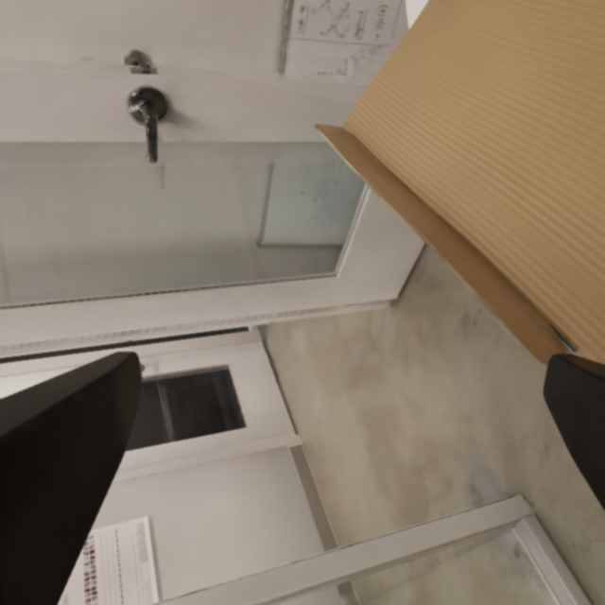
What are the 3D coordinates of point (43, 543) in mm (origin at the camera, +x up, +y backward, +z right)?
(-35, -74, -37)

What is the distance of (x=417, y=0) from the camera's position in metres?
0.63

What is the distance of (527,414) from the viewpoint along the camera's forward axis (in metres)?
1.53

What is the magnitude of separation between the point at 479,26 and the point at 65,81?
106.8cm

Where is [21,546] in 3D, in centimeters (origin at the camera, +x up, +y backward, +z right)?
(-3.3, -6.9, -3.8)

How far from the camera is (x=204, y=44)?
1355 millimetres

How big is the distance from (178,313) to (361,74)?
976 millimetres

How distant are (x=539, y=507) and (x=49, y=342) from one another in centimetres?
166.9

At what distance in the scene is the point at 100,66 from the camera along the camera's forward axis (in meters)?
1.12

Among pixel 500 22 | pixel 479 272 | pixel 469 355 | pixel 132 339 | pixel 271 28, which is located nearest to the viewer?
pixel 479 272

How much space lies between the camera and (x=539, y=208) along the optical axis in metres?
0.21

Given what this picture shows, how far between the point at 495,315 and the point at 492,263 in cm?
3.9

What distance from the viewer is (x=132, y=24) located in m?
1.27

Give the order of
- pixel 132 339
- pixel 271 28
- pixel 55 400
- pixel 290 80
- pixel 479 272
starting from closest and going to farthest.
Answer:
pixel 55 400 < pixel 479 272 < pixel 290 80 < pixel 271 28 < pixel 132 339

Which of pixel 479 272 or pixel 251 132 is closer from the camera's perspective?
pixel 479 272

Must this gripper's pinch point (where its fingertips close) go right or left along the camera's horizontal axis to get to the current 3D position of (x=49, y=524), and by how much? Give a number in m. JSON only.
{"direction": "left", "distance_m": 0.046}

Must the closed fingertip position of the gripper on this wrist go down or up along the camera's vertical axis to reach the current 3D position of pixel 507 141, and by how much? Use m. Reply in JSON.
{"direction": "up", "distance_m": 0.089}

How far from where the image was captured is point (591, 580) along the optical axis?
1.38 m

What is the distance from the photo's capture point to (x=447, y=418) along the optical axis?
191.8 centimetres

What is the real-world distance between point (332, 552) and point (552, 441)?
2.260 ft

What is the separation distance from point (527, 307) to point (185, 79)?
114.9 centimetres

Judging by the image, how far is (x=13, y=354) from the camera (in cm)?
177.0

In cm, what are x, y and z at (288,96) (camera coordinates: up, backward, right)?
(51.1, -128.0, -3.4)

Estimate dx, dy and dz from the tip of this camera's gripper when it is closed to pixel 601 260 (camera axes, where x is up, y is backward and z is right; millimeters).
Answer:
(31, -75, 99)

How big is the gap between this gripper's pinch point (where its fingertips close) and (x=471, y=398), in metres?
1.79

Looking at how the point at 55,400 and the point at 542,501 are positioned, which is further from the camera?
the point at 542,501

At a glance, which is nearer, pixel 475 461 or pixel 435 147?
pixel 435 147
